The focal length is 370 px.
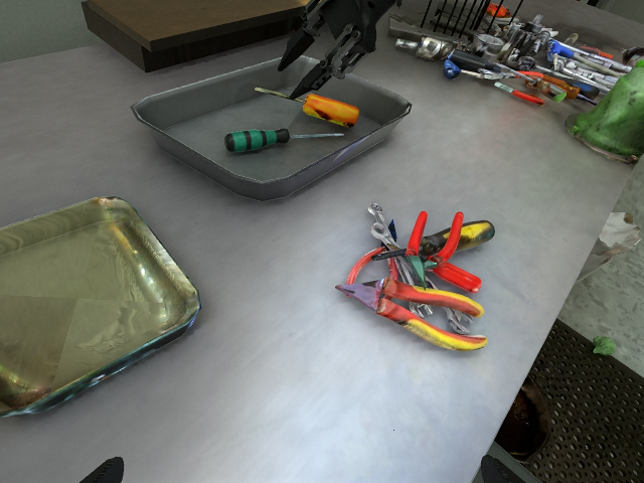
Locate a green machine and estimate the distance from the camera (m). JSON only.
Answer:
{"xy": [629, 120], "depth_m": 0.699}

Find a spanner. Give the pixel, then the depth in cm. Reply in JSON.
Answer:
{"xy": [455, 315], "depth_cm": 40.8}

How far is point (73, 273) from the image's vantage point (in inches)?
14.30

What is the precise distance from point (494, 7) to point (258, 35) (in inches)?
31.60

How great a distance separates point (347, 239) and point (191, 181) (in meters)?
0.22

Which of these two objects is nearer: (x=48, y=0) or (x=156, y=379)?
(x=156, y=379)

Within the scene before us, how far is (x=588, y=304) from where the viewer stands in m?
1.69

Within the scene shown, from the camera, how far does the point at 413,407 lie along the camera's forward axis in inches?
13.62

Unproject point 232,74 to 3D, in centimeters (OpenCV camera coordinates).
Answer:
(-14.2, -26.4, 58.8)

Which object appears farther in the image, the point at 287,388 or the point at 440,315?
the point at 440,315

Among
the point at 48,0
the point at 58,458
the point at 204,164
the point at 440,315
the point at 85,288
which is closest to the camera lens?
the point at 58,458

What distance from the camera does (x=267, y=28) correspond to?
2.610 feet

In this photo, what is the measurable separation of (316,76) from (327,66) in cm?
2.1

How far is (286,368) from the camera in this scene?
13.63 inches

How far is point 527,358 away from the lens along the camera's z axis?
1.323 ft

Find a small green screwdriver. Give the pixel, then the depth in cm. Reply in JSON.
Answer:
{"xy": [251, 137], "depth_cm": 52.0}

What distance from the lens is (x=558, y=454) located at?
1.23 metres

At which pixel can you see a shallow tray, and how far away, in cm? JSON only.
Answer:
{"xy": [41, 297], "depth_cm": 34.1}

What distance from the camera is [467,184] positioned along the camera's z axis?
590mm

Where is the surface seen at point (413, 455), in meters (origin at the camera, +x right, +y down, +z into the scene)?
(0.076, 0.180, 0.319)

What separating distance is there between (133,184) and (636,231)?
1.85 meters
